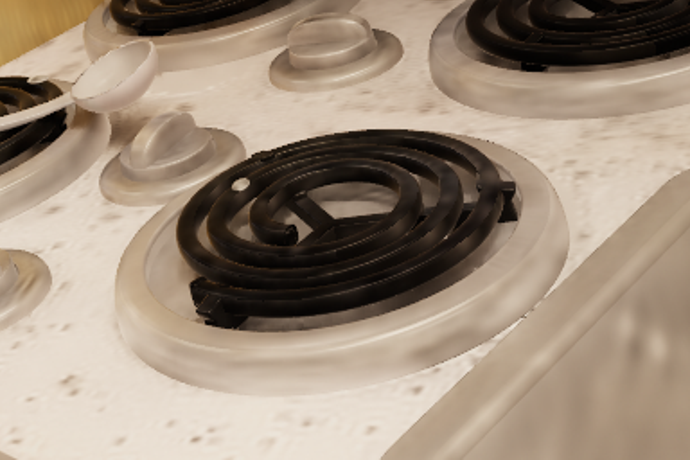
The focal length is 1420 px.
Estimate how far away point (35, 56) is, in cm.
68.8
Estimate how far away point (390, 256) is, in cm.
38.5
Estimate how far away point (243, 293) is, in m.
0.384
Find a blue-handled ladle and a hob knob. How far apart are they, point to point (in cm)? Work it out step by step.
Blue-handled ladle: at (123, 72), depth ≈ 56.2 cm
Hob knob: at (354, 44), depth ≈ 55.9 cm
Difference across the image ≈ 9.2 cm
Depth difference = 56.2 − 55.9 = 0.3 cm
Distance = √(difference across the image² + depth difference²) = √(9.2² + 0.3²) = 9.2 cm
